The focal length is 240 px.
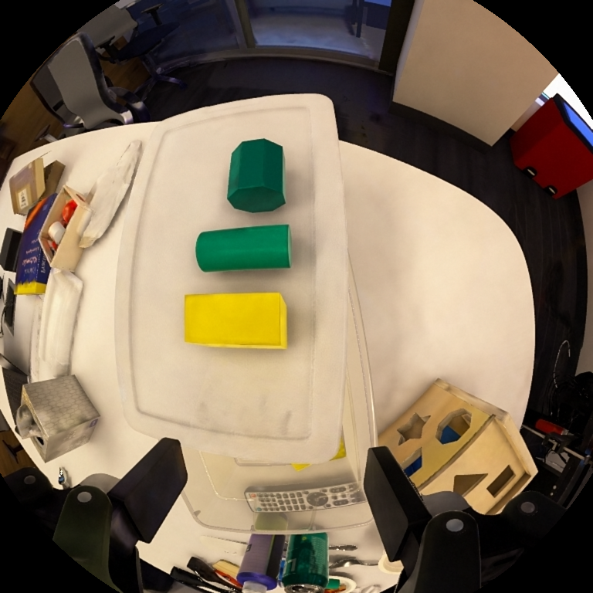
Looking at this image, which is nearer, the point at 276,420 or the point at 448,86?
the point at 276,420

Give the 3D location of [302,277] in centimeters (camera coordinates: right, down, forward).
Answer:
(0.4, -1.3, 16.3)

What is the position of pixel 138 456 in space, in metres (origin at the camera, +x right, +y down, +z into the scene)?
(-0.282, 0.286, 0.289)

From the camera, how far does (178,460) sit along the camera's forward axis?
0.06m

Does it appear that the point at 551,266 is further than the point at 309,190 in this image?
Yes

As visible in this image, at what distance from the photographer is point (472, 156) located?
1028 millimetres

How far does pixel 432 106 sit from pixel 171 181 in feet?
4.94

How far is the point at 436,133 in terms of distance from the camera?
105.7 cm

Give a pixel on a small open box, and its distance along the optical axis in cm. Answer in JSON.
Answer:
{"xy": [65, 249], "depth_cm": 28.3}

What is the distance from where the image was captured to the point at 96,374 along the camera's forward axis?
1.007 ft

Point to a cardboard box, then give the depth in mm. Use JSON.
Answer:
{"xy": [59, 167], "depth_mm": 351}

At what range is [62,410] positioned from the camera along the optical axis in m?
0.23

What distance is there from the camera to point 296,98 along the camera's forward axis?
6.87 inches

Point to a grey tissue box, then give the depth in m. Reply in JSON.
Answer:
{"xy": [52, 408], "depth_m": 0.212}

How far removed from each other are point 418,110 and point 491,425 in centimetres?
157.3

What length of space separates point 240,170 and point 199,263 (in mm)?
65

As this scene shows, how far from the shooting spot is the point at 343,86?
1.13m

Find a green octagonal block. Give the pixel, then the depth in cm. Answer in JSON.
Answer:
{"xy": [249, 174], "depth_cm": 13.1}

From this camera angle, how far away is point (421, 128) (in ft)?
3.50

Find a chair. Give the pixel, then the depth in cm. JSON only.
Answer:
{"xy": [110, 110], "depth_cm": 53.5}

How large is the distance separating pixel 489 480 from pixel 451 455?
0.243 feet

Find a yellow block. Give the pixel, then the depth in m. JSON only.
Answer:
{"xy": [235, 326], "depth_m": 0.131}
